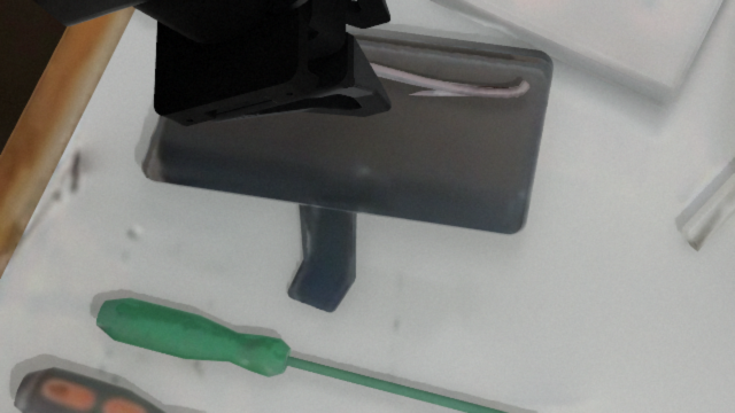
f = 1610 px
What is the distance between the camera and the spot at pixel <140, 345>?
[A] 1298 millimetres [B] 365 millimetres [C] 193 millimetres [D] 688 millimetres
[D]
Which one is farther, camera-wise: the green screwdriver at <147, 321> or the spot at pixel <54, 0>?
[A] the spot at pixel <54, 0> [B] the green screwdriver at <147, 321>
[B]
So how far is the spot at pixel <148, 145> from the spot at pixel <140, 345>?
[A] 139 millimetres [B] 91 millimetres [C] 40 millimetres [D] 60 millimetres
[B]
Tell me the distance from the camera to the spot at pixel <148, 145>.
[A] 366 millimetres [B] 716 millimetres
[B]
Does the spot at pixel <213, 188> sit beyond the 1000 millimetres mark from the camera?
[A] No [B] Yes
[A]
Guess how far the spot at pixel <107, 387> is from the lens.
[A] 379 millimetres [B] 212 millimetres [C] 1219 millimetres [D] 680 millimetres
[D]
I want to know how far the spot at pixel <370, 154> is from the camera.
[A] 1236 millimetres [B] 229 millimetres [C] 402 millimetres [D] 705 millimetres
[D]
